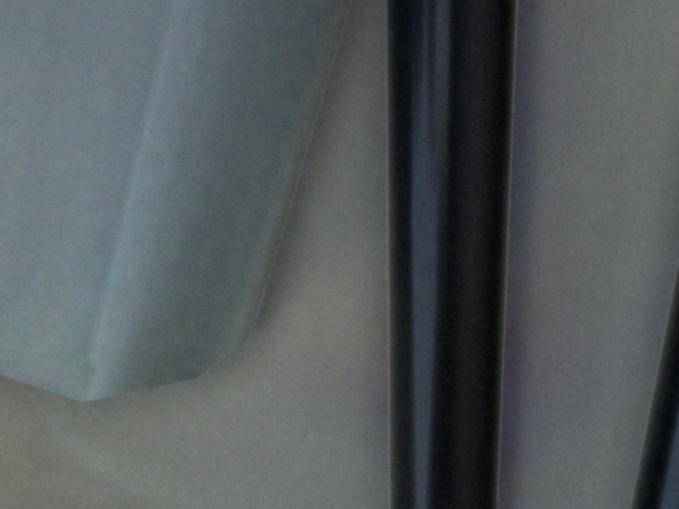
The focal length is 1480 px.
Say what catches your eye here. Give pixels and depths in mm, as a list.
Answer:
- black straw (460, 255): 133 mm

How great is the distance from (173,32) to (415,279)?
3.4 centimetres

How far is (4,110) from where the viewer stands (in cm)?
12.0

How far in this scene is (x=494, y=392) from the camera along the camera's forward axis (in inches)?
5.63

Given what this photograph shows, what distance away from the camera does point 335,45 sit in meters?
0.135

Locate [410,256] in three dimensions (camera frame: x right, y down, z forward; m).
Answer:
(0.006, 0.000, 0.135)

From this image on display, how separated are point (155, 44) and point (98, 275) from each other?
0.021 metres

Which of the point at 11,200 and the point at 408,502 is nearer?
the point at 11,200

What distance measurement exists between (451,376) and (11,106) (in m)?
0.047

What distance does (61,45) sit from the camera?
117 mm

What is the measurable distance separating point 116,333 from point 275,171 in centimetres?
2.0

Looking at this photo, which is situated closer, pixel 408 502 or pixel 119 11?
pixel 119 11

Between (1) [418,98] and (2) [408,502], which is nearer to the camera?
(1) [418,98]

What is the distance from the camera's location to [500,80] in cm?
12.7

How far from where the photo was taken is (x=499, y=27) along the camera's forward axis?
4.91 inches

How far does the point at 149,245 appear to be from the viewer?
12.7 cm

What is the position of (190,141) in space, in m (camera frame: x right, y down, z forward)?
(-0.012, -0.009, 0.123)

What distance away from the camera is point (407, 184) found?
0.132 m
